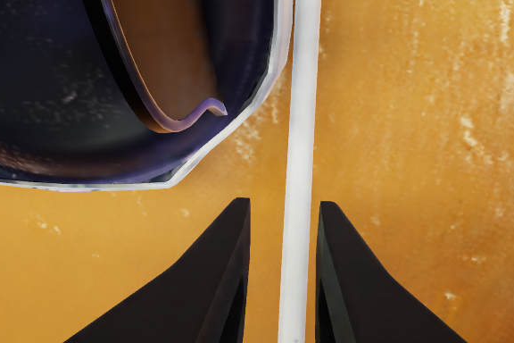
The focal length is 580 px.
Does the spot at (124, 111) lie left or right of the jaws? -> left
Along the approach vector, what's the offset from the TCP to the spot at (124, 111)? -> approx. 28 mm
